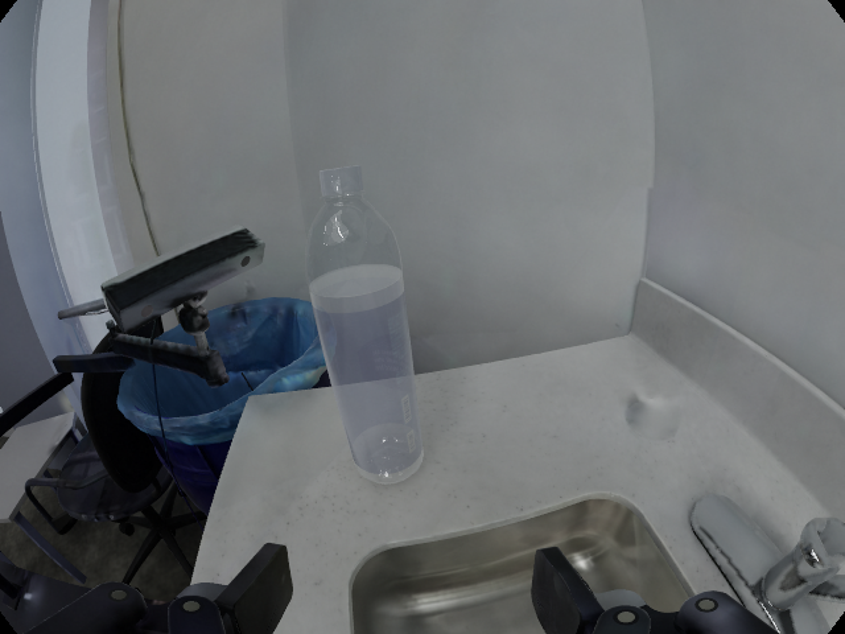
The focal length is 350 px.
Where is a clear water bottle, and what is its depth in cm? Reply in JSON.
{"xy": [361, 246], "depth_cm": 22.3}
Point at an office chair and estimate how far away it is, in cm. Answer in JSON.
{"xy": [130, 481], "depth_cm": 57.5}
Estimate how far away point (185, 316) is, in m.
0.298
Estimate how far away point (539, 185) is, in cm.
54.2
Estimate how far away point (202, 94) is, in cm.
73.2
